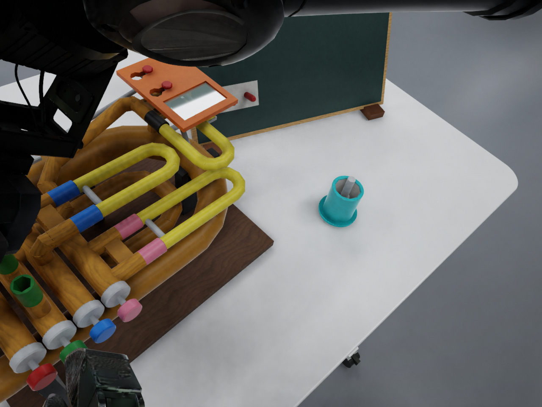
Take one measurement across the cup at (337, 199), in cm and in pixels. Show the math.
Real size ≈ 4.1 cm
Edges: (326, 195), (356, 207)
Apparent size = sqrt((356 - 326)^2 + (207 - 195)^2) = 32 px
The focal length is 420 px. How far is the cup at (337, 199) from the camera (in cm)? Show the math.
Distance = focal length * real size / apparent size = 420 * 4.1 / 32 = 53.8 cm
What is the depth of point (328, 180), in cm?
61.1
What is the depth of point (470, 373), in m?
1.284
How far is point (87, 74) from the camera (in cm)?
24.1
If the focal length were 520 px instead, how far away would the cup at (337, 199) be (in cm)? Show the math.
Distance = focal length * real size / apparent size = 520 * 4.1 / 32 = 66.6 cm
